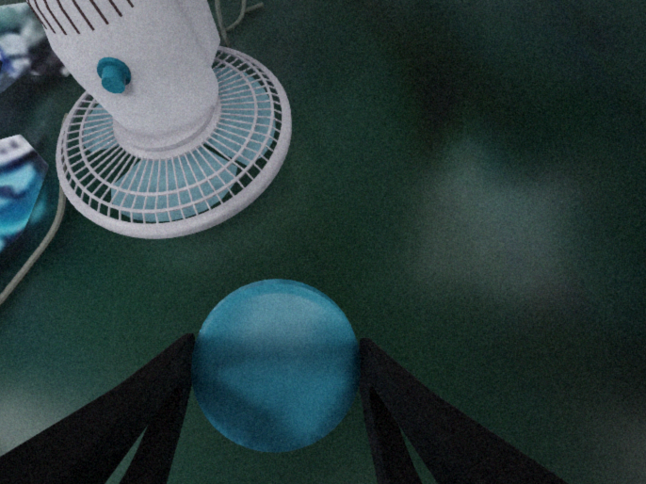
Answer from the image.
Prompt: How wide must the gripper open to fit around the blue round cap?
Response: about 0.057 meters

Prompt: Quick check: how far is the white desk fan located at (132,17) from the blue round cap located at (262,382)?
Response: about 0.208 meters

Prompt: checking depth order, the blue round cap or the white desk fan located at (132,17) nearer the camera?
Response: the blue round cap

